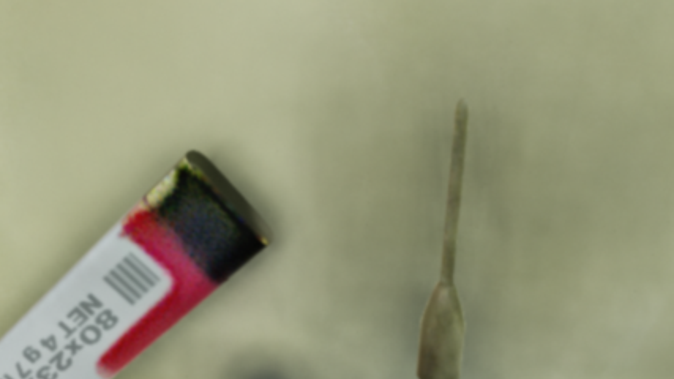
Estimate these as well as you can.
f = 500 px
Could you estimate how far point column 444, row 267 is from the camera in millimetres?

86

Estimate the real-world distance between point column 60, row 337 and point column 458, row 332. Use millimetres.

83

How far away does point column 60, row 337 sit from the point where this was shot in millimetres?

108

How much distance lies between point column 444, row 267 and point column 149, row 278, point to point in millimetres?

59

